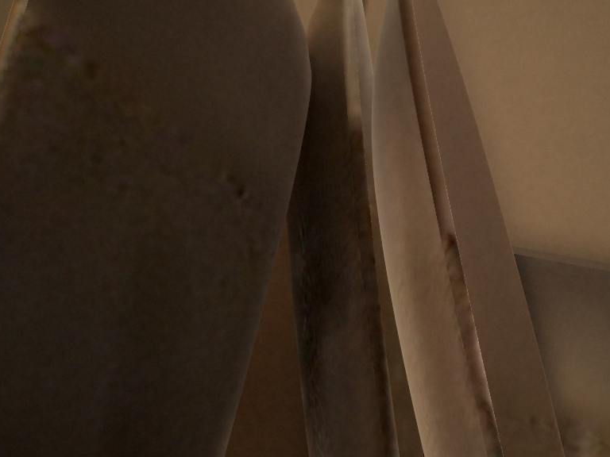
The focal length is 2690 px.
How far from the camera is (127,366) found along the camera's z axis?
19.05 inches

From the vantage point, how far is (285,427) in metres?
0.73

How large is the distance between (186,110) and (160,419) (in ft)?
0.19

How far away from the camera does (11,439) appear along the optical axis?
1.552ft

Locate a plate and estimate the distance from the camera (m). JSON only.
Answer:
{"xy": [428, 136], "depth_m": 0.519}

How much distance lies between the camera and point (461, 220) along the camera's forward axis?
68.1cm

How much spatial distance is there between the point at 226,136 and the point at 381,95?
65mm

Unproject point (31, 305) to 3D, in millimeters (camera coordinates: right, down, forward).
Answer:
(-48, 14, 470)

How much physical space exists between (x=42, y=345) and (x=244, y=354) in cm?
5.2

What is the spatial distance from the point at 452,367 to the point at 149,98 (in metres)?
0.08

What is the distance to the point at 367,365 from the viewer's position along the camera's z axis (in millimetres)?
530

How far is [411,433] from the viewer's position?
0.71 meters

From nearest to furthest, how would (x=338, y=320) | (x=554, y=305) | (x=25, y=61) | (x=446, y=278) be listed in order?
(x=25, y=61)
(x=446, y=278)
(x=338, y=320)
(x=554, y=305)

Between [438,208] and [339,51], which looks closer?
[438,208]

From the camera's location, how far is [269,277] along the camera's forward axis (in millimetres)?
517

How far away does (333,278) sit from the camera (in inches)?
21.43

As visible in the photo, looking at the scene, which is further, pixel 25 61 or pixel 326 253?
pixel 326 253

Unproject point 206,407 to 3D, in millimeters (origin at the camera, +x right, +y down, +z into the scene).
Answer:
(-18, 34, 503)
